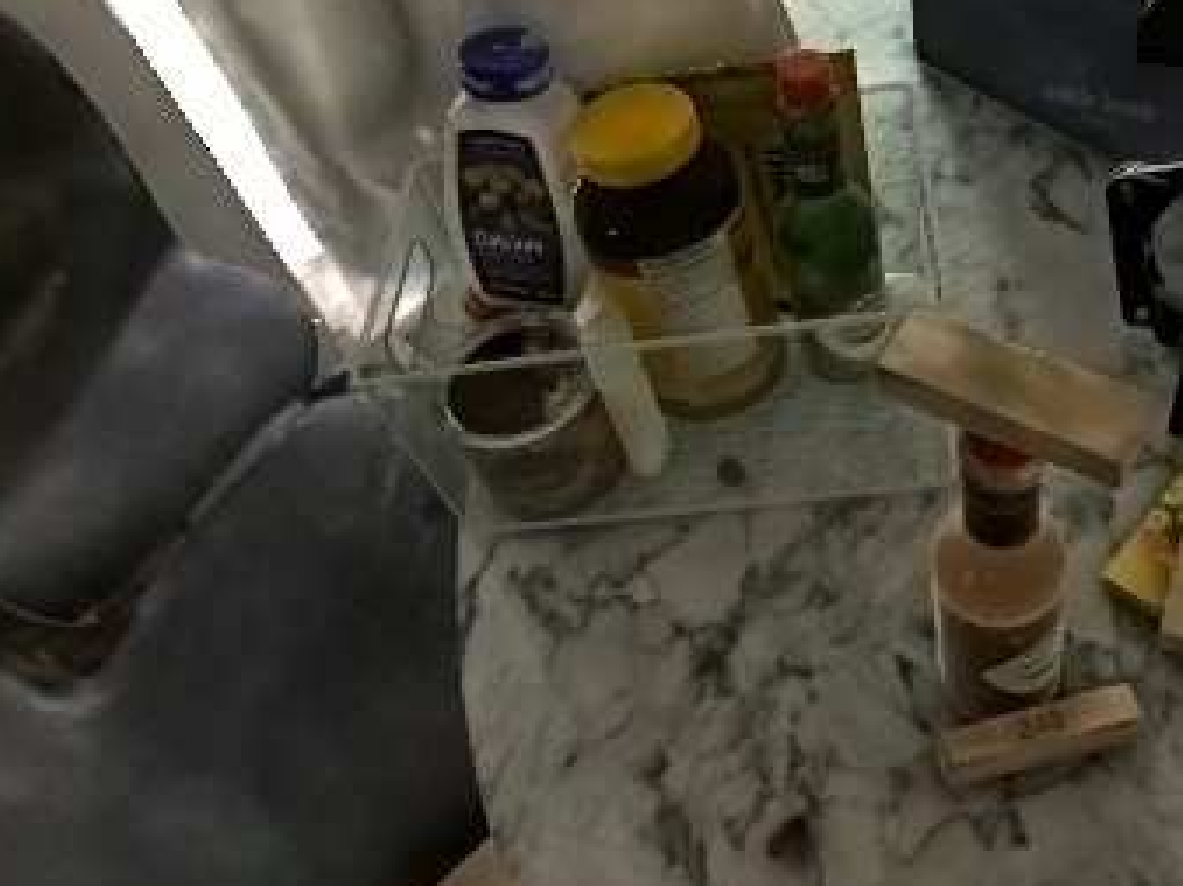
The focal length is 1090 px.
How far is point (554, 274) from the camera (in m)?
0.535
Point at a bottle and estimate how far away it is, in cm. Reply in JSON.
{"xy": [999, 593], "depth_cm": 36.7}
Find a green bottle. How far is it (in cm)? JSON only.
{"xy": [848, 260], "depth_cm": 49.5}
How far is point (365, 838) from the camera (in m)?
0.793
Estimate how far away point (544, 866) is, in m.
0.440
